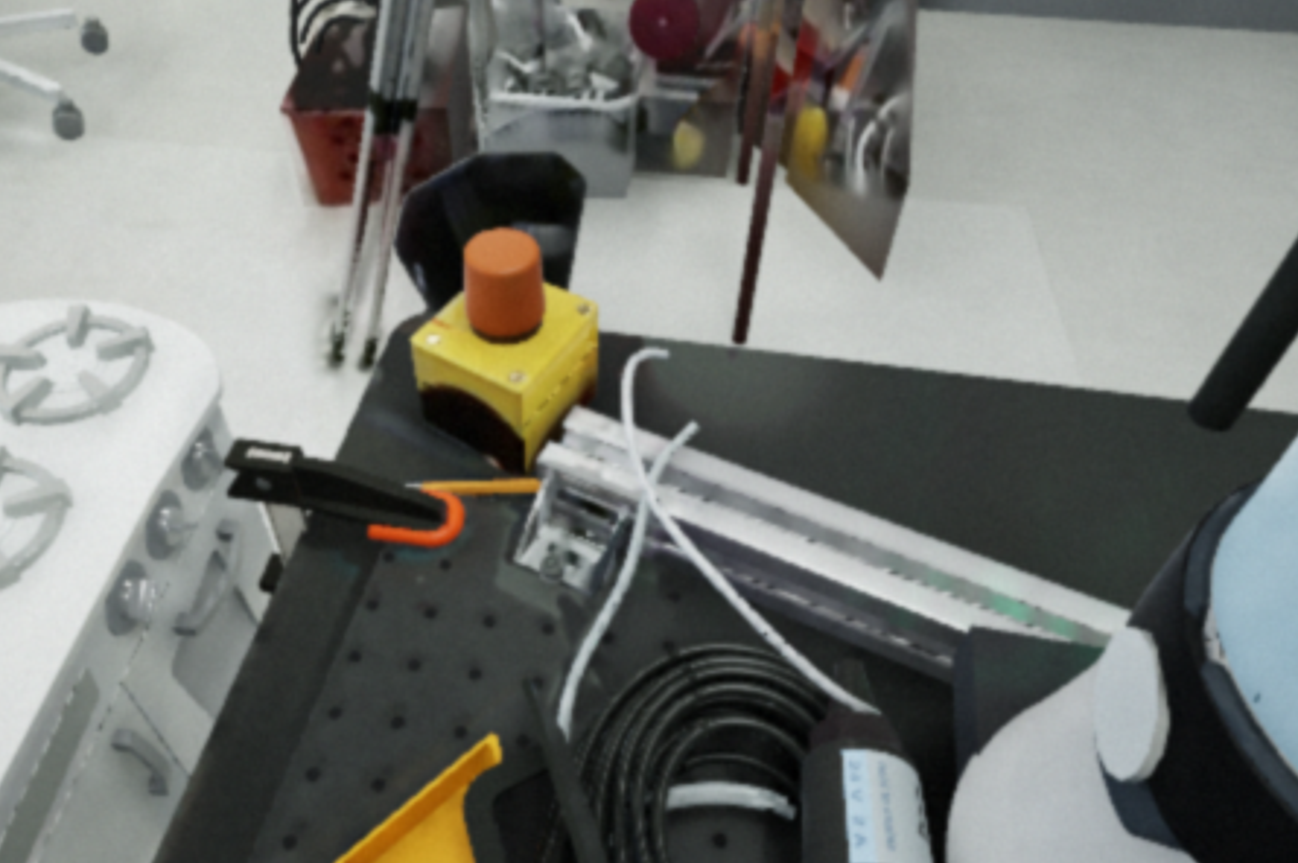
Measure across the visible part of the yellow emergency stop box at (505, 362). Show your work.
Real size ≈ 9.5 cm
Edges: (456, 445), (551, 286)
Size in pixels = sqrt((551 - 456)^2 + (445 - 286)^2) = 185 px
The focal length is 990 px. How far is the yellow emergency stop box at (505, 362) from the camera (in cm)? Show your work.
Depth = focal length * real size / size in pixels = 990 * 9.5 / 185 = 50.8 cm
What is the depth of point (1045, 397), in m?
0.547
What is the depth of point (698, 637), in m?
0.425
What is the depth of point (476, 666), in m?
0.414
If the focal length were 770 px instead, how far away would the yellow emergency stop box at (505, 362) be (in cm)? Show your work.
Depth = focal length * real size / size in pixels = 770 * 9.5 / 185 = 39.5 cm
